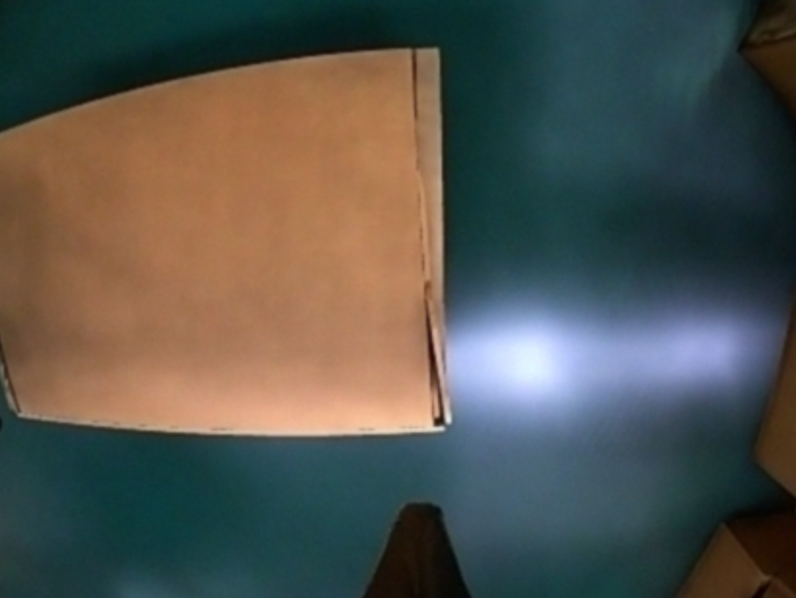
The move that takes the tool tip to the brown cardboard box at <304, 193>, in its own frame, is 3.2 centimetres left, 5.5 centimetres up and 6.1 centimetres forward.
For the fingers to line up with point <246, 503>, the hand should shift 9.6 centimetres left.
